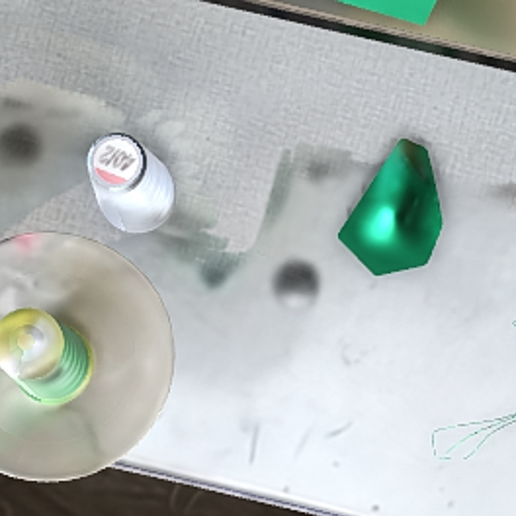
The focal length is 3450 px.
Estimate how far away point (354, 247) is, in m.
1.809
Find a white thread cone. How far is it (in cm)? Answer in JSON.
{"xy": [118, 163], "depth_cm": 171.2}
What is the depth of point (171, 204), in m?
1.807
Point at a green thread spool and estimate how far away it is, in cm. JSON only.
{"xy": [34, 358], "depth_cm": 162.9}
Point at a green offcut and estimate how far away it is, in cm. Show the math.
Position in the image: (382, 233)
Edge pixels: (368, 269), (433, 172)
Apparent span = sqrt((433 - 368)^2 + (269 - 172)^2) = 117 px
Real span: about 6.1 cm
Depth = focal length * real span / apparent span = 3450 * 6.1 / 117 = 179.9 cm
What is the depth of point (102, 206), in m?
1.780
